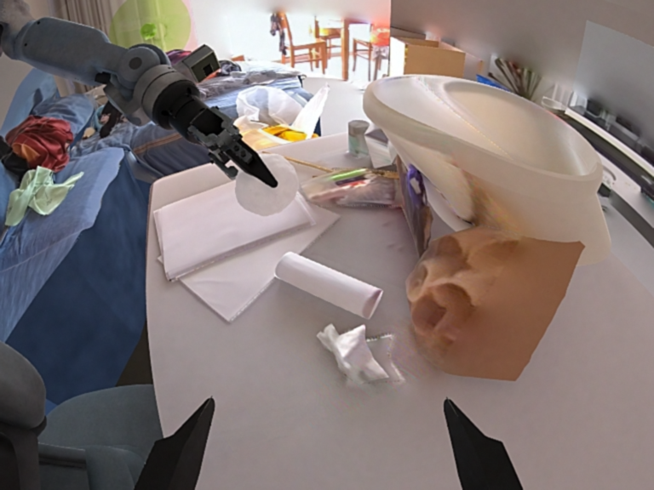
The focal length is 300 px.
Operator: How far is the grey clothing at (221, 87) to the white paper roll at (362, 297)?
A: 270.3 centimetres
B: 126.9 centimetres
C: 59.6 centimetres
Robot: B
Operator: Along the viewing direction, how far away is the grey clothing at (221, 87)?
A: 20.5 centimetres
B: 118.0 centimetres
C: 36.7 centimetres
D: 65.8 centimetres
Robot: B
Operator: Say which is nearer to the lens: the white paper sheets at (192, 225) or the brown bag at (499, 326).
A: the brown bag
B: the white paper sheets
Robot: A
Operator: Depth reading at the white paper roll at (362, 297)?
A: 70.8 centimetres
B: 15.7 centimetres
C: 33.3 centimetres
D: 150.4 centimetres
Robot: C
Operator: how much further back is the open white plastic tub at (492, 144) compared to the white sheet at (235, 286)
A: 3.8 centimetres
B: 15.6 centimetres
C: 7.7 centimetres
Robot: B
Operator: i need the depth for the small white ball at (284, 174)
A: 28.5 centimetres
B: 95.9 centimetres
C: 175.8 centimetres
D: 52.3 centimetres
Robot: A
